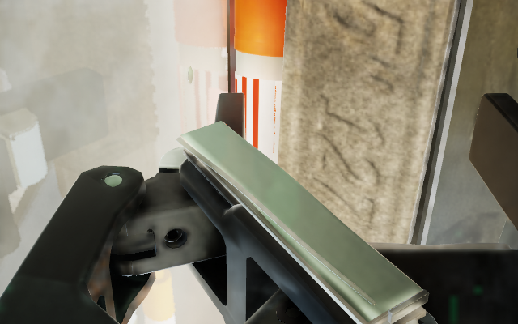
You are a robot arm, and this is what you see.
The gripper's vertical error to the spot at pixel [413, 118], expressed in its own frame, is 5 mm down.
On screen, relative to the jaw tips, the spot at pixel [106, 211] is lower.
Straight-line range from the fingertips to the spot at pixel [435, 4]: 38 mm.
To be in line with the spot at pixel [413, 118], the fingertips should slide 20 mm right.
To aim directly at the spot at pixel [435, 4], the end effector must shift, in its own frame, up.
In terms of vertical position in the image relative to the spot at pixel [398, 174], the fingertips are further up.
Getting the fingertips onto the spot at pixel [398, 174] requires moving 18 mm right, 26 mm down and 9 mm forward.
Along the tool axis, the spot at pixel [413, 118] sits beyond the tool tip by 8 mm.
